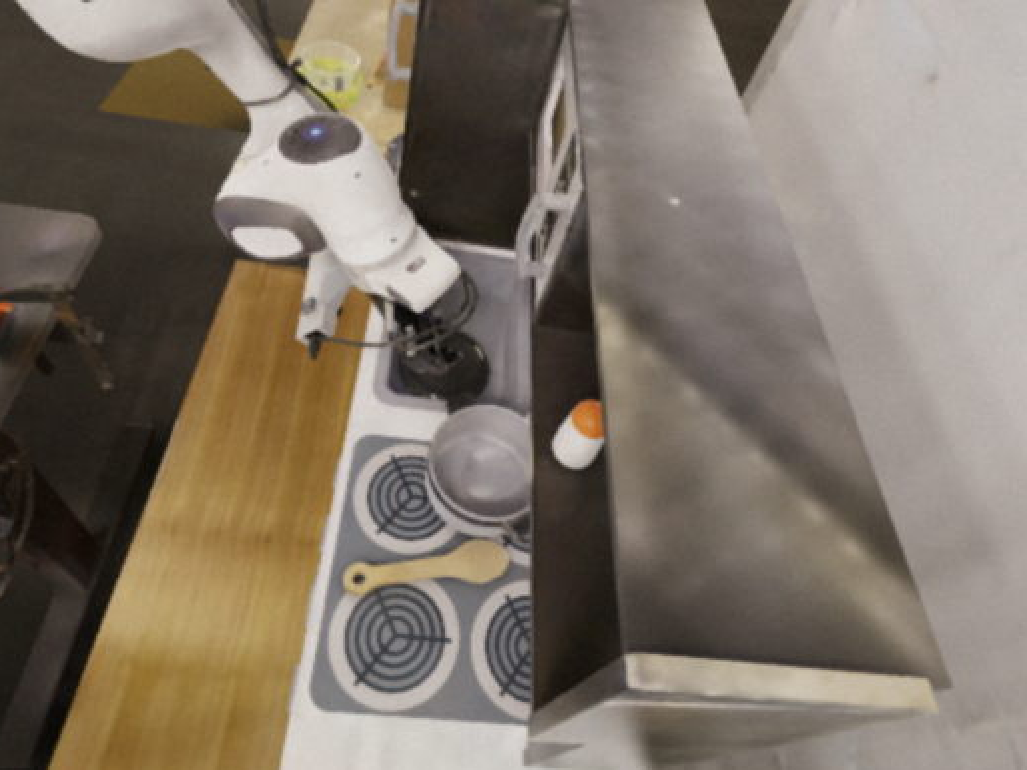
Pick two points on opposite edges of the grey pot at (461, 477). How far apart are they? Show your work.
Actual span ≈ 13.2 cm
Opposite edges: (477, 403), (477, 536)
Apparent span = 536 - 403 = 133 px
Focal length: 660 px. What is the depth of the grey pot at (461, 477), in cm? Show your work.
Depth = focal length × actual span / apparent span = 660 × 13.2 / 133 = 65.5 cm
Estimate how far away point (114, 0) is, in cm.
45.0
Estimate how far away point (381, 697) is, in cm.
56.7
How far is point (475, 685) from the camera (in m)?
0.59
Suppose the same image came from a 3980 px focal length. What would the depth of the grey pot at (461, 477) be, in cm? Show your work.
Depth = focal length × actual span / apparent span = 3980 × 13.2 / 133 = 395.0 cm
